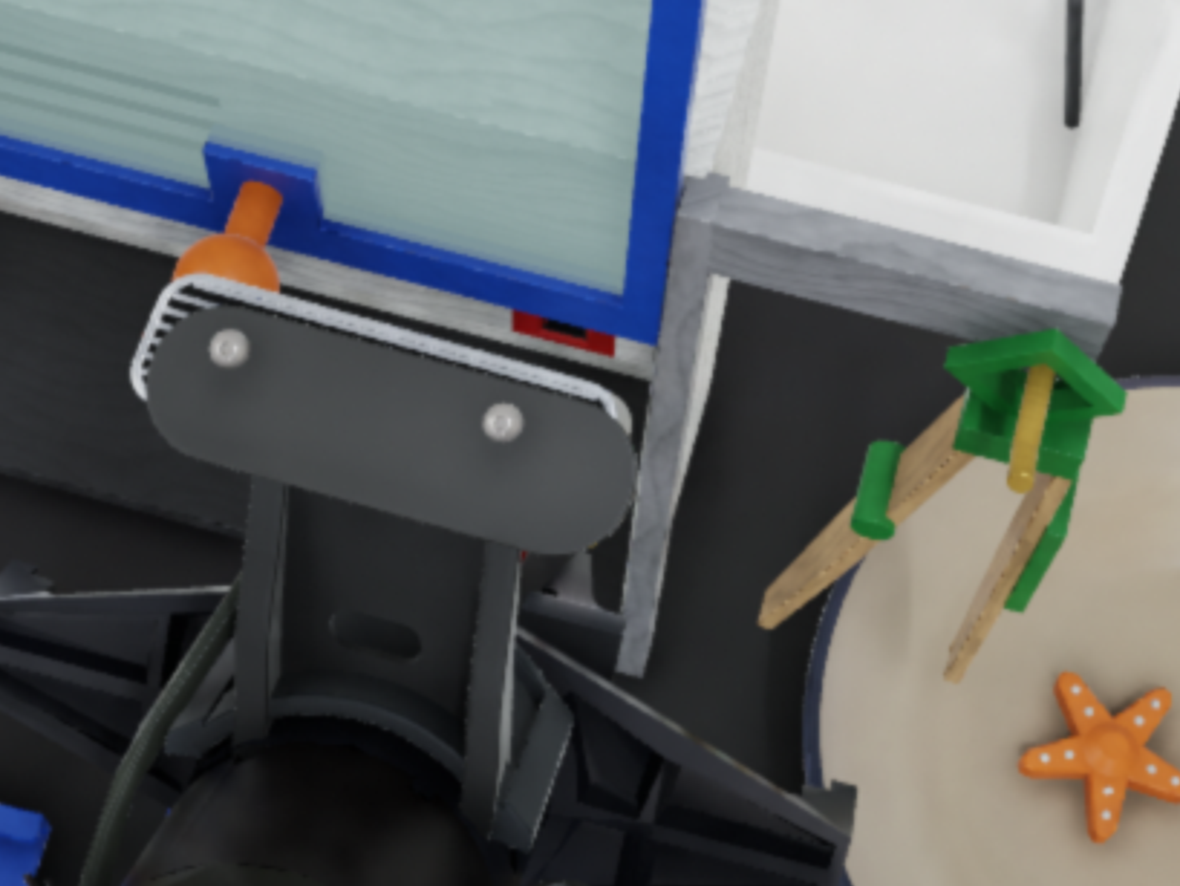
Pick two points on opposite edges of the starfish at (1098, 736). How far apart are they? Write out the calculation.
Physical size ~ 4.3 cm
Endpoints: (1053, 694), (1170, 802)
Size in the image = sqrt((1170 - 1053)**2 + (802 - 694)**2) = 159 px
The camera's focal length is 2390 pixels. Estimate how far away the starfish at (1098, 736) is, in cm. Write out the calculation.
Distance = focal length * physical size / size in the image = 2390 * 4.3 / 159 = 64.6 cm
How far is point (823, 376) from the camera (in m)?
0.743
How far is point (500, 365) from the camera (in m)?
0.375
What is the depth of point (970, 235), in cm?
69.3
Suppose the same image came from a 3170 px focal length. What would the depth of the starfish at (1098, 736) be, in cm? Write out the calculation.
Distance = focal length * physical size / size in the image = 3170 * 4.3 / 159 = 85.7 cm
